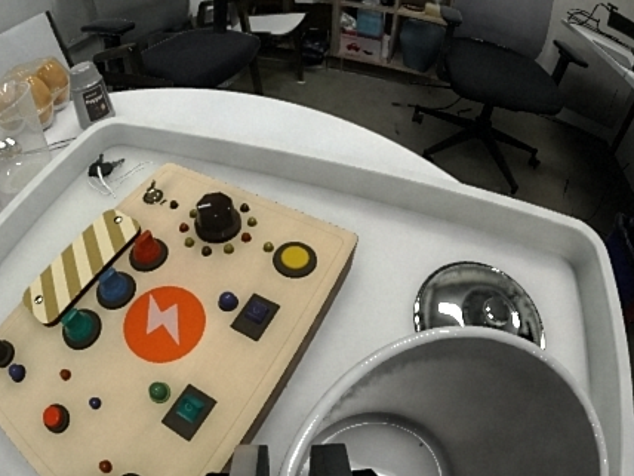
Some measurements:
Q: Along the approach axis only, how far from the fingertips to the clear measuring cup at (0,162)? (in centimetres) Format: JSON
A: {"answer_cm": 17.7}
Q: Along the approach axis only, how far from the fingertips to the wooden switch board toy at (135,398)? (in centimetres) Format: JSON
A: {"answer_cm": 6.5}
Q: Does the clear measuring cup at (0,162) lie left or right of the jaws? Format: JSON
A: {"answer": "left"}
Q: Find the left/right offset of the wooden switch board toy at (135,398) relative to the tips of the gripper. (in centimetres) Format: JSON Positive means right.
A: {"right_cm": -6.4}
